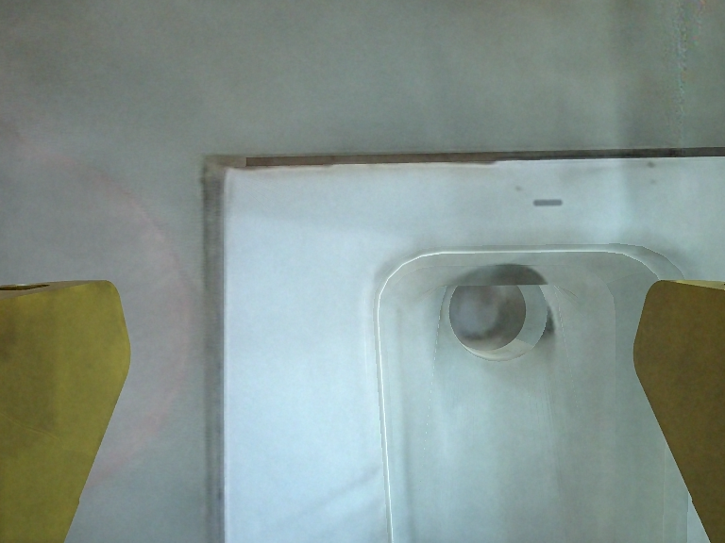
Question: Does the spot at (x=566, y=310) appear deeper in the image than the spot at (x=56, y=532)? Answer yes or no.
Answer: yes

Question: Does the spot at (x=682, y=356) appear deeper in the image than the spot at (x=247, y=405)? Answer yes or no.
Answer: no

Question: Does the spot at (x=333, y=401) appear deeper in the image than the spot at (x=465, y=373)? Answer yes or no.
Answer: no

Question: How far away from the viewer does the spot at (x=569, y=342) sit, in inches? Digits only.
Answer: 20.0

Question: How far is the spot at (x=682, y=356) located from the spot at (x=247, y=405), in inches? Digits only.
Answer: 14.2

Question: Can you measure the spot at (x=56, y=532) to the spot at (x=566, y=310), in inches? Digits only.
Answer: 19.6

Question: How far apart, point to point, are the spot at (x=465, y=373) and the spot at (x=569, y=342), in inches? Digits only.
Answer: 3.9

